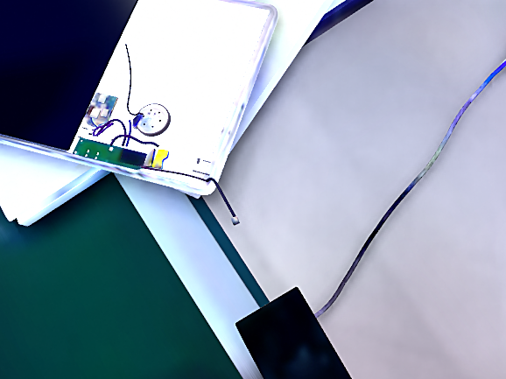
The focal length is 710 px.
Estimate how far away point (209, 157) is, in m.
0.511
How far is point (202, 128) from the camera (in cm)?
52.1
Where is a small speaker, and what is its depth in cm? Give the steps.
Location: (147, 126)
Edge pixels: (142, 134), (163, 106)
Apparent size = √((163 - 142)² + (134 - 106)²) = 35 px
Real size ≈ 2.6 cm
Distance = focal length · real size / apparent size = 710 · 2.6 / 35 = 52.7 cm
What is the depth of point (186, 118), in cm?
52.6
